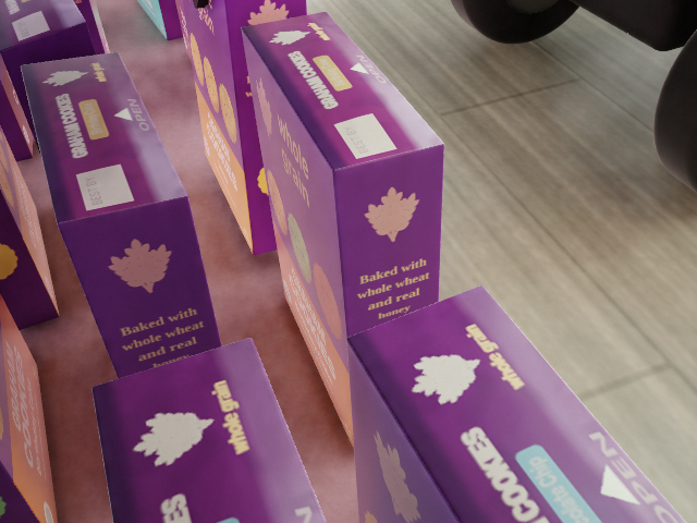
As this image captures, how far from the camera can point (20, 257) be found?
0.448 meters

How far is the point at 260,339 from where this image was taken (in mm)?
463

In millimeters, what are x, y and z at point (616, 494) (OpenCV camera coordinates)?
(61, 53, 164)

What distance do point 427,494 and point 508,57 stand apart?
2.659ft

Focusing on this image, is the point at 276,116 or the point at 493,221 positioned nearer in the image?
the point at 276,116

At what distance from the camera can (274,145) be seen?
14.15 inches

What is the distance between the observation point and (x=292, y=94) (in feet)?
1.007

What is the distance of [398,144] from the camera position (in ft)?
0.906

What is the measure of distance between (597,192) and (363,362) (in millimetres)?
555

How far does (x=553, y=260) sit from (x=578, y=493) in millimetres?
483

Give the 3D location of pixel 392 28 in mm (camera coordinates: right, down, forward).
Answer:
(60, -315, 984)

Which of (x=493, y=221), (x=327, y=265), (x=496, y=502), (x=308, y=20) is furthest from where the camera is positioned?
(x=493, y=221)

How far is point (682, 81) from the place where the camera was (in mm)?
582

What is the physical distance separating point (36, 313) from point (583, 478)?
0.405 meters

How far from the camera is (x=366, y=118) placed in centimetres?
28.8

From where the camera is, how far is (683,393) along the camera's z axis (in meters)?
0.518

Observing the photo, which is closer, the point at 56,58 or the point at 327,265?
the point at 327,265
